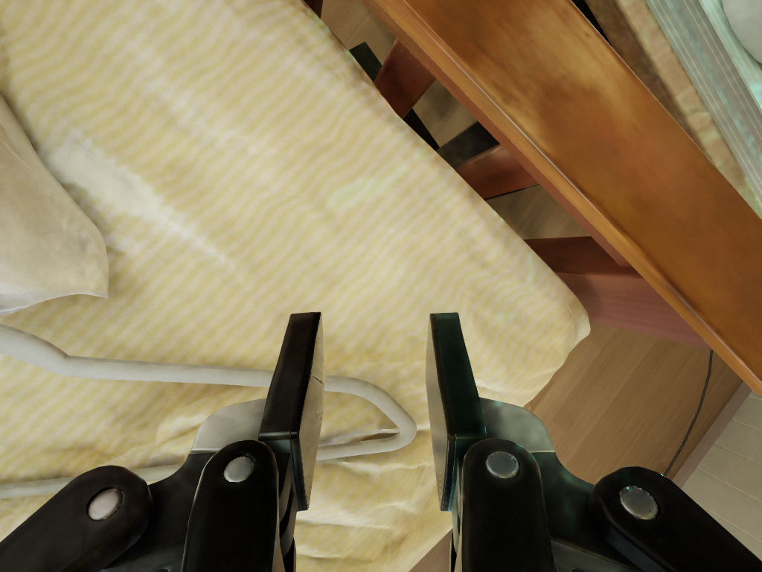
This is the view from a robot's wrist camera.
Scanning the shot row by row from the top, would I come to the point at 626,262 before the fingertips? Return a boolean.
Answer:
true
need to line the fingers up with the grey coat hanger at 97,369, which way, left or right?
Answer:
left
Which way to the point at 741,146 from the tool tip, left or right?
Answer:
right
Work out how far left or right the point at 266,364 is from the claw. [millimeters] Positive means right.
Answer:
-68
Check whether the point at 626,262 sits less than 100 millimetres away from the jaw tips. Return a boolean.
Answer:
false
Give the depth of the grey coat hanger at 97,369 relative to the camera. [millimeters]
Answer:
232
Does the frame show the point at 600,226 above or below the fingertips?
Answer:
above
